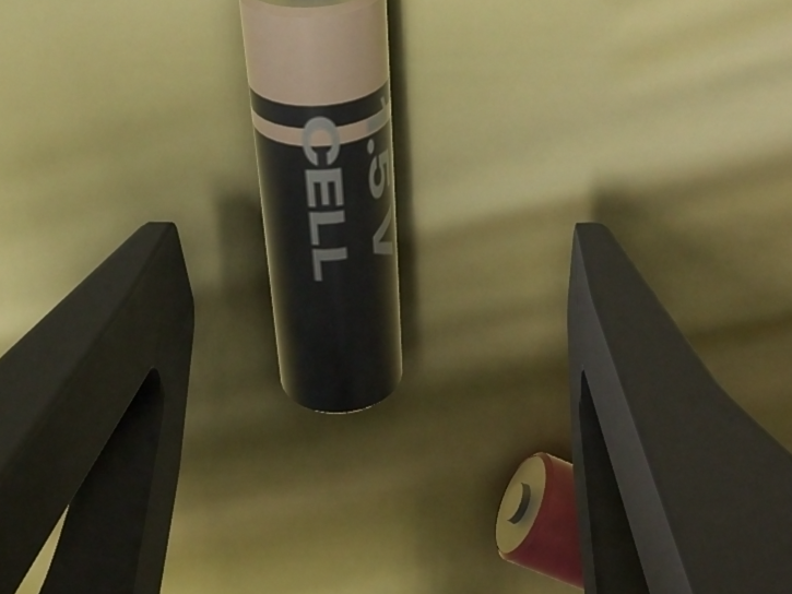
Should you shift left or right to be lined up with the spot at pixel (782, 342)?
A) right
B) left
A)
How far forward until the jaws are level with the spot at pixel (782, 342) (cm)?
1.1 centimetres
